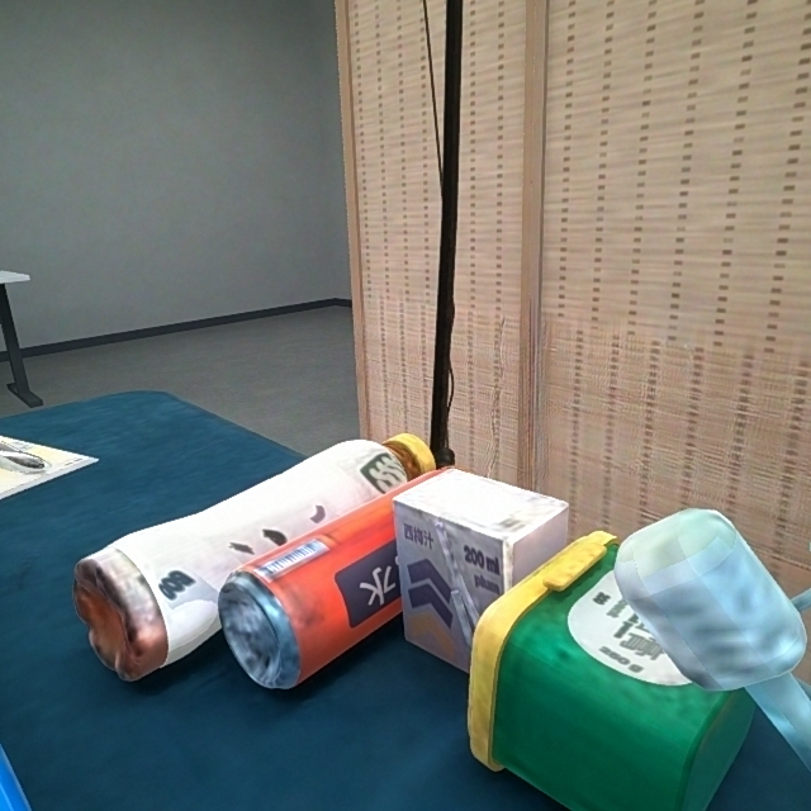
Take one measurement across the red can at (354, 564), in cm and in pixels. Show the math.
Physical span ≈ 5.3 cm
Edge pixels: (332, 520), (384, 623)
Apparent span = √((384 − 332)² + (623 − 520)²) = 115 px
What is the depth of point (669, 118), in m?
0.83
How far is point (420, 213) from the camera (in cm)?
121.4
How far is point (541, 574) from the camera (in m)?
0.23
